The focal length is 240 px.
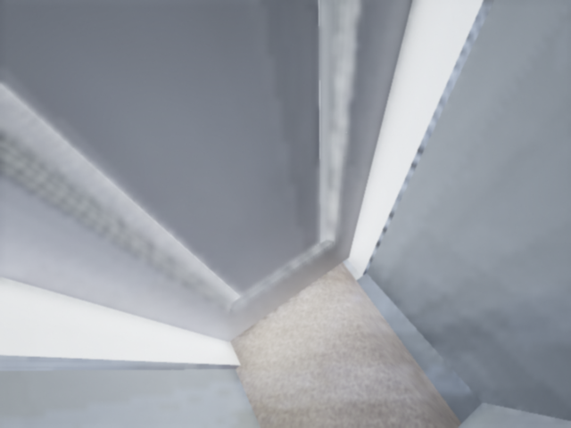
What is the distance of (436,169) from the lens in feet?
1.142

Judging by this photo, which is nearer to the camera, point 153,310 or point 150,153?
point 150,153

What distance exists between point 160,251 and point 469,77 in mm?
402

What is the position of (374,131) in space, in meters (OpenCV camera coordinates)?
(0.134, -0.125, 0.364)

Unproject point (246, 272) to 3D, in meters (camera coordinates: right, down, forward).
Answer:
(-0.074, 0.111, 0.457)

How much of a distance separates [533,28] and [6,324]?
486mm

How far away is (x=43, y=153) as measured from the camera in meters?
0.170

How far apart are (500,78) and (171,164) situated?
0.322 meters

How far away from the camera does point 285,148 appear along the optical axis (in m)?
0.287

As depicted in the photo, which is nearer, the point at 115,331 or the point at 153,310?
the point at 115,331

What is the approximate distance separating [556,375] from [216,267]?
1.764 feet

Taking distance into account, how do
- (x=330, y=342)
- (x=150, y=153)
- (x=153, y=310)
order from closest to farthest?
(x=150, y=153), (x=153, y=310), (x=330, y=342)

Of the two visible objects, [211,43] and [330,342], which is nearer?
[211,43]

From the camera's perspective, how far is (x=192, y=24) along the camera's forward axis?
0.159 meters

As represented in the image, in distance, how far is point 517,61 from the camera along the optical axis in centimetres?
21.5

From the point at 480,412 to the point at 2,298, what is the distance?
873mm

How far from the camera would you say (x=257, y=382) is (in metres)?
0.669

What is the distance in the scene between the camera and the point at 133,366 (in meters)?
0.310

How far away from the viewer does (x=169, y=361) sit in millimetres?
371

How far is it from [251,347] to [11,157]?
28.10 inches

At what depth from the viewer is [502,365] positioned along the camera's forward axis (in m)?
0.451

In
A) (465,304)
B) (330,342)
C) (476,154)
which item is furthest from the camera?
(330,342)

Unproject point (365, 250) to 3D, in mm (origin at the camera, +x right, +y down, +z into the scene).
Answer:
(220, 99, 663)
